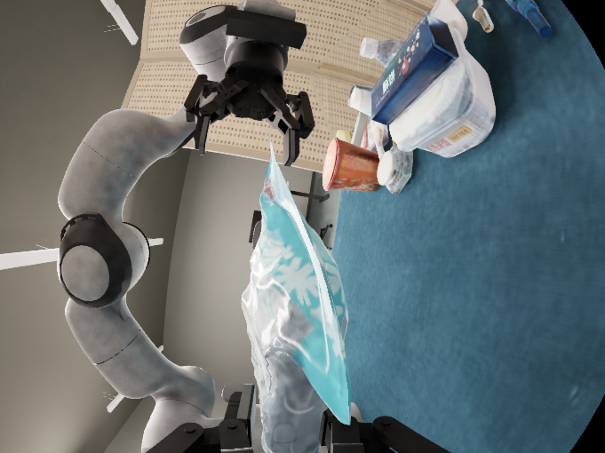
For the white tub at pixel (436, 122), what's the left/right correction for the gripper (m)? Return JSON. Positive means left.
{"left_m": -0.175}
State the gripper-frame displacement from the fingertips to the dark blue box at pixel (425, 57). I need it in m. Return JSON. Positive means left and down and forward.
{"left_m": -0.148, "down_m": -0.278, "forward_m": 0.044}
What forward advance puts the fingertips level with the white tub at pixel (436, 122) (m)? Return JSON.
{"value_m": 0.085}
